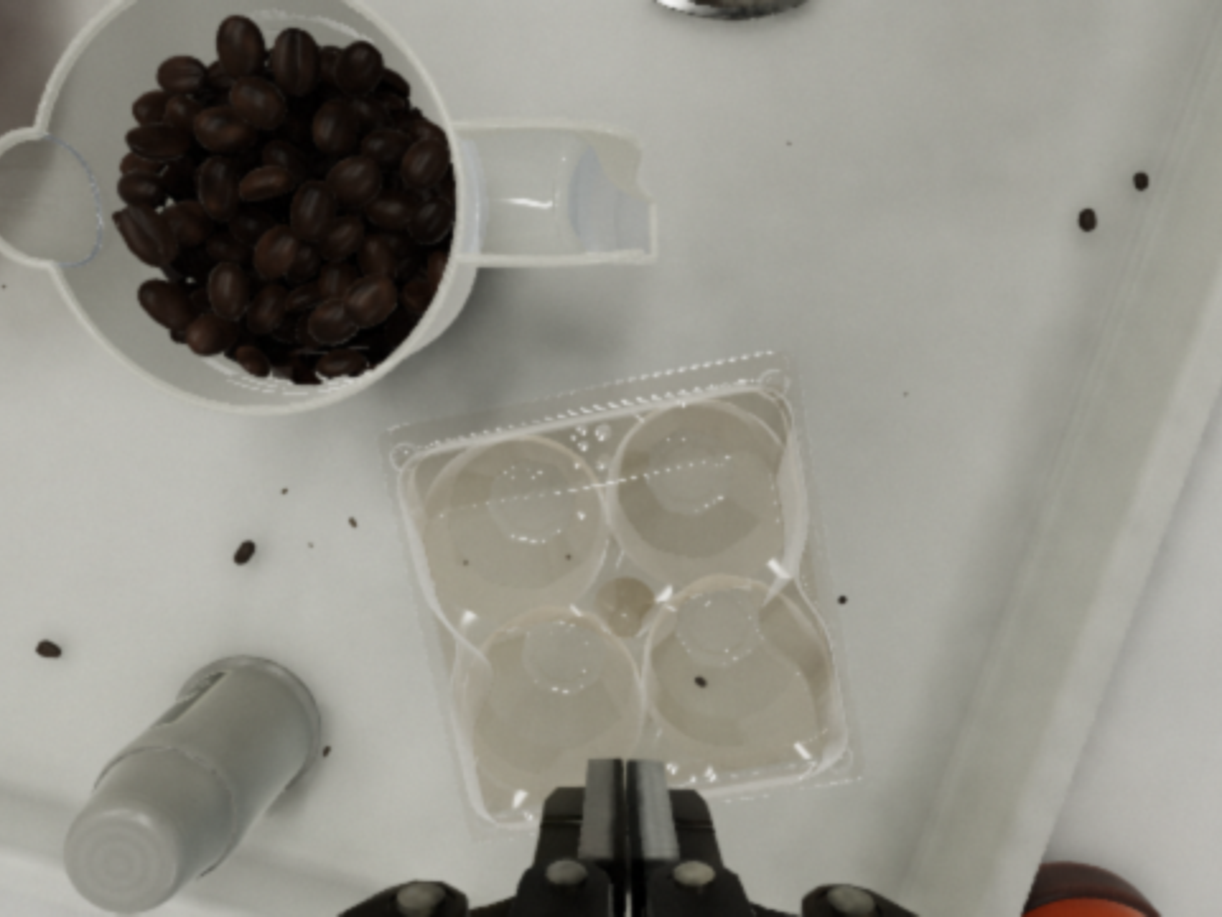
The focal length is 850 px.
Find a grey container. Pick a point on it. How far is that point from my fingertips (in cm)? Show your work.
Where the fingertips would meet: pixel (624, 816), depth ≈ 15.3 cm
Grey container: pixel (248, 757), depth ≈ 22.3 cm
Forward = object depth - fingertip depth = 22.3 - 15.3 = 7.0 cm
Right of the fingertips ≈ -9.7 cm
Down from the fingertips ≈ 1.4 cm
Total distance = sqrt(forward^2 + right^2 + down^2) = sqrt(7.0^2 + (-9.7)^2 + 1.4^2) = 12.0 cm
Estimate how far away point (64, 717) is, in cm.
26.4
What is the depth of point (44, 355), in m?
0.25
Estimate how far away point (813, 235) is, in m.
0.24
